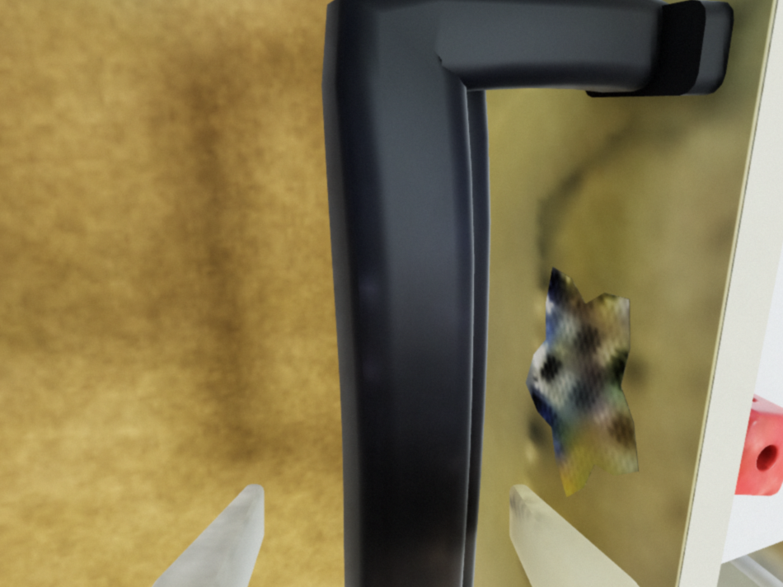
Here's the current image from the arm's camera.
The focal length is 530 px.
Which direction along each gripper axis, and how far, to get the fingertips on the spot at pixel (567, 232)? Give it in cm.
right: 5.9 centimetres, up: 7.8 centimetres and forward: 2.0 centimetres
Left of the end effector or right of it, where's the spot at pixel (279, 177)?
left
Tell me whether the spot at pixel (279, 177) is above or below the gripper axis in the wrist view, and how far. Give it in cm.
up: 10.7 centimetres
